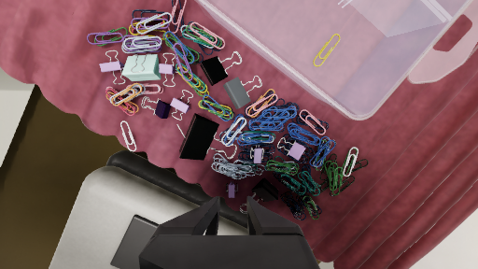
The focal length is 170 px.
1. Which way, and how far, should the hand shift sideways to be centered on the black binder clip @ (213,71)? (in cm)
1.6 to the left
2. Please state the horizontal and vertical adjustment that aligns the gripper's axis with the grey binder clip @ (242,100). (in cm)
0.8 to the right, then 9.0 up
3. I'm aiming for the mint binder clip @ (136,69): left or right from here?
left
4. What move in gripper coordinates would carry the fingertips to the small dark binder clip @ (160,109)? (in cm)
6.4 to the left, then 8.2 up, then 1.2 forward
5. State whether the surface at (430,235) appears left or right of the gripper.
right
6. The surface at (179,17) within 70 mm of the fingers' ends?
Nope
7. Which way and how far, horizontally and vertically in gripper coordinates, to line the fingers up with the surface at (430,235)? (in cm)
21.7 to the right, then 5.7 down
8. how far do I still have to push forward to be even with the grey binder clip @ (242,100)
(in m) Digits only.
0.011
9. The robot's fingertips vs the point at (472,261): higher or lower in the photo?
Higher
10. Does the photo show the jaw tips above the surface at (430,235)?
Yep
